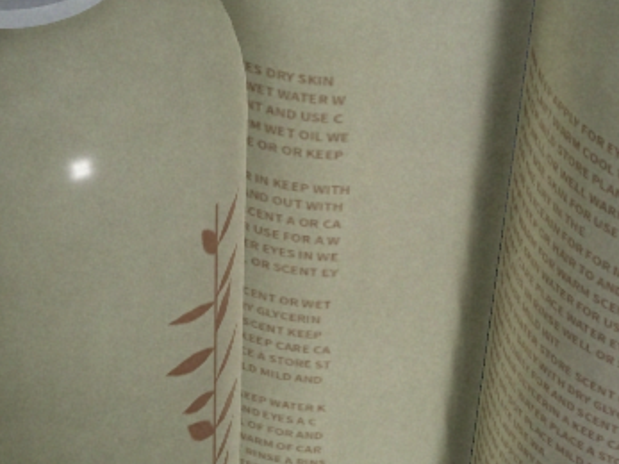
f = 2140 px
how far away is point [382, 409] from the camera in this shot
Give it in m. 0.345
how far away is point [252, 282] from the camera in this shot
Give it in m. 0.325
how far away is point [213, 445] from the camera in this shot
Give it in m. 0.306
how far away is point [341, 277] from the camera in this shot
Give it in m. 0.321
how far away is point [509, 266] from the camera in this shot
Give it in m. 0.325
